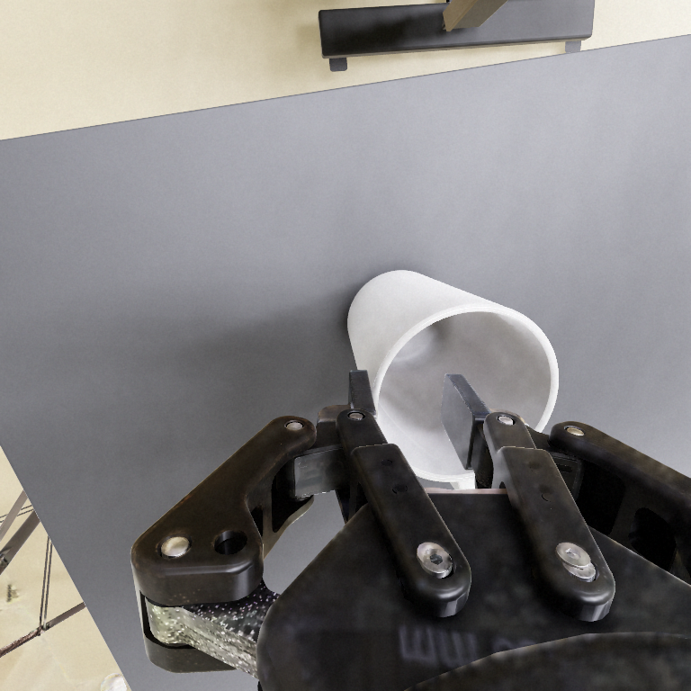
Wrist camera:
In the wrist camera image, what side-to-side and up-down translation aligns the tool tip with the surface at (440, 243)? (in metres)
0.045 m to the right and 0.047 m up

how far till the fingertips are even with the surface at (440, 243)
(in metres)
About 0.129 m

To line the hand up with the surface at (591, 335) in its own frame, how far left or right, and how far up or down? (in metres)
0.171 m to the right and 0.023 m down

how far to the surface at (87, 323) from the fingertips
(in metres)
About 0.217 m

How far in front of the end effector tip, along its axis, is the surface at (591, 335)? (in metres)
About 0.141 m

